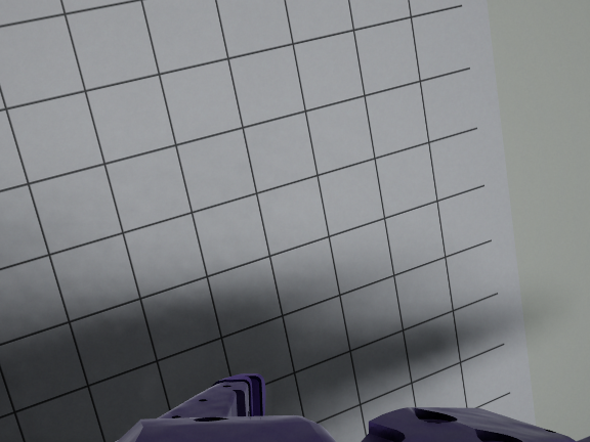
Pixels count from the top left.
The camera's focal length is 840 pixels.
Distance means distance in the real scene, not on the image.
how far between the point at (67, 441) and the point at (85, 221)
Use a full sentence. From the point at (67, 441) to the point at (85, 221) it is 55 mm.
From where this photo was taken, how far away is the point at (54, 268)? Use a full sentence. Measured from the camera, the point at (54, 268) is 196 mm away.
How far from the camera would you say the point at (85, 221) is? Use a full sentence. The distance from the camera to the point at (85, 221) comes out to 197 mm.
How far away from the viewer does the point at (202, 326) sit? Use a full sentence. Seen from the camera, the point at (202, 326) lies at a depth of 214 mm.
